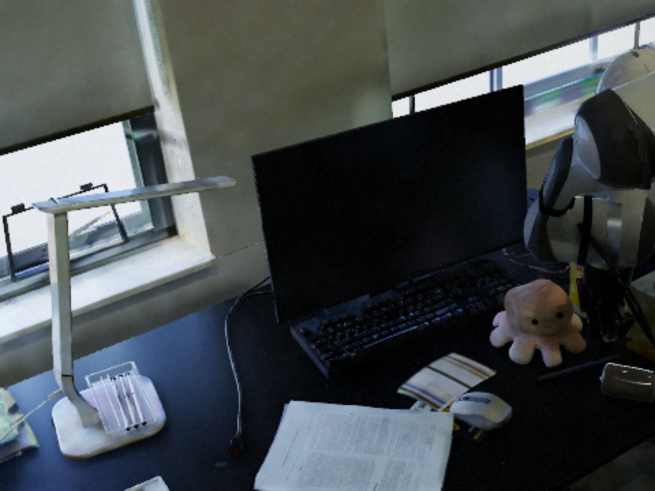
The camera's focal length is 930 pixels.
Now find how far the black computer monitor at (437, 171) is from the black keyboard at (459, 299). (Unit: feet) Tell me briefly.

About 0.8 feet, straight-line.

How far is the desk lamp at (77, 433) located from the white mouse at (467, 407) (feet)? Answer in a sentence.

It's about 2.1 feet.

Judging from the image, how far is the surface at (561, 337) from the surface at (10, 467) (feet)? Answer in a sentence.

The distance is about 3.1 feet.

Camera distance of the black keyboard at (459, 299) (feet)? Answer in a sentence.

The black keyboard at (459, 299) sits about 5.8 feet away.

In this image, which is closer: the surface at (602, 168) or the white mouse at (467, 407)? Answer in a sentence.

The surface at (602, 168) is in front.

